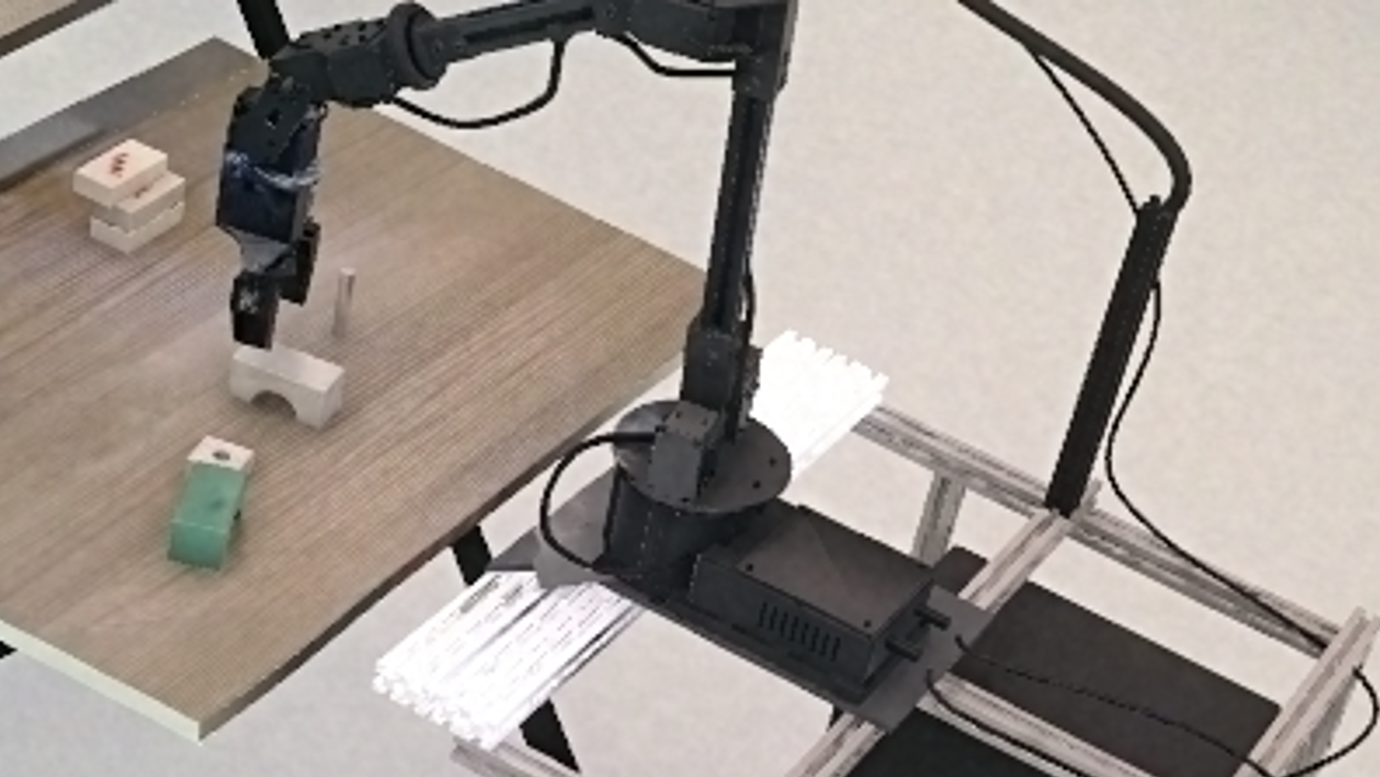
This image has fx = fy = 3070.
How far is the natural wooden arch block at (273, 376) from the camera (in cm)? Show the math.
Real span ≈ 7.0 cm
Opposite edges: (230, 360), (340, 401)
Span in the image = √((340 - 230)² + (401 - 360)²) = 117 px
Depth = focal length × real span / span in the image = 3070 × 7.0 / 117 = 183.7 cm
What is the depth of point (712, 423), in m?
1.765
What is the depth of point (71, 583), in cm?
170.2
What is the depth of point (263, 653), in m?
1.696
